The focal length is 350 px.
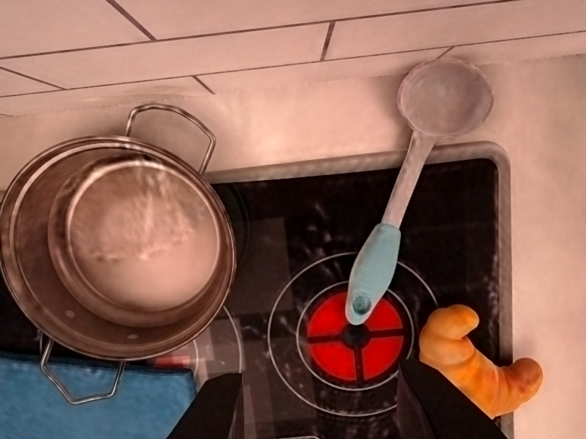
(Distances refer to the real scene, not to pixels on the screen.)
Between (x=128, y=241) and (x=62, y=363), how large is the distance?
0.074 metres

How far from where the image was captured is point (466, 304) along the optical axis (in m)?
0.182

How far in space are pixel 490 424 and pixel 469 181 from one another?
0.115 meters

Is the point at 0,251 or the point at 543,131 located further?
the point at 543,131

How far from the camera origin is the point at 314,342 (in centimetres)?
18.5

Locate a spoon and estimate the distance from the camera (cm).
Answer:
(463, 108), 16.5 cm

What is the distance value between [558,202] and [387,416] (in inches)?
5.63

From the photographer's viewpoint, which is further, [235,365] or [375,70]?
[235,365]

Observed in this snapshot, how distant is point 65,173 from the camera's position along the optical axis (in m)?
0.159

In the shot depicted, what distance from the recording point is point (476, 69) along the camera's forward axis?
14.8cm

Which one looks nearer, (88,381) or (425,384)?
(425,384)

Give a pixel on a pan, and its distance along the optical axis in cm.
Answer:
[147,230], 17.5 cm

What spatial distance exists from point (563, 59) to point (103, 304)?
25.5 centimetres

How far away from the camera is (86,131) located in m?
0.173

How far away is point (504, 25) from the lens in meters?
0.117

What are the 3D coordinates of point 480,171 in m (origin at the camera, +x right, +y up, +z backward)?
(0.091, 0.023, -0.171)

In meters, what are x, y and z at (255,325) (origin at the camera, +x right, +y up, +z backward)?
(-0.020, -0.055, -0.184)

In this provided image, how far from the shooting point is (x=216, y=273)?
17.7cm

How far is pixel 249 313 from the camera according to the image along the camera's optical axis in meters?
0.183
